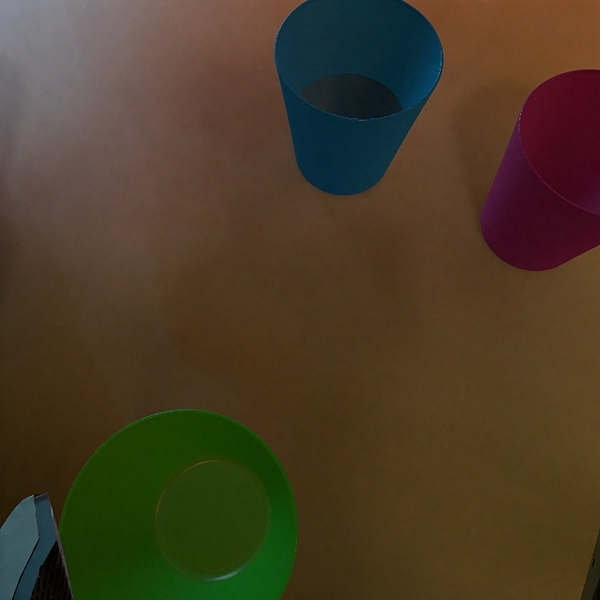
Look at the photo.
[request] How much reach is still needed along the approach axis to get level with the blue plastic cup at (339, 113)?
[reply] 21.5 centimeters from the fingertips.
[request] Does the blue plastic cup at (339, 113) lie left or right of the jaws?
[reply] Right, I think.
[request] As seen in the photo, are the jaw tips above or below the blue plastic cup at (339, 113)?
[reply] In the photo, the jaw tips are below the blue plastic cup at (339, 113).
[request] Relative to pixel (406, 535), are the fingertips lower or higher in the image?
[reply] The fingertips are higher in the image.
